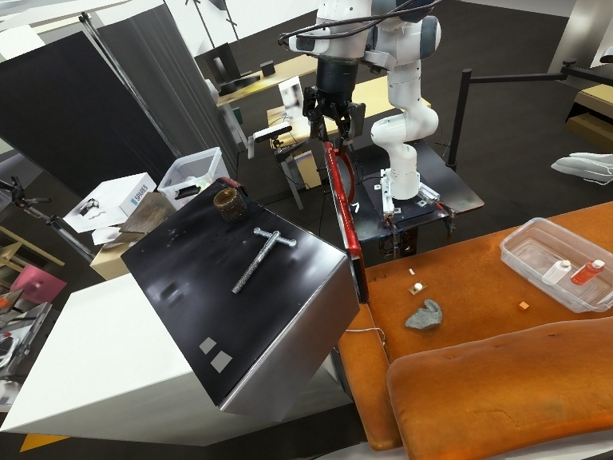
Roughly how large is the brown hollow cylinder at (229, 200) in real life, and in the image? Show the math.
Real size ≈ 5.9 cm
Endpoints: (217, 209), (239, 194)
Size in pixels = √((239 - 217)² + (209 - 194)²) = 27 px
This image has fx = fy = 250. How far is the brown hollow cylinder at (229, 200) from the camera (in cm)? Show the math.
Depth = focal length · real size / size in pixels = 250 · 5.9 / 27 = 54.6 cm
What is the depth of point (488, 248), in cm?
133.8
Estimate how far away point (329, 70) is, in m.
0.438
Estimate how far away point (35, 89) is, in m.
1.438
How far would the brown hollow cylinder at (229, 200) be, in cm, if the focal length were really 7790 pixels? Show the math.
Depth = focal length · real size / size in pixels = 7790 · 5.9 / 27 = 1702.3 cm
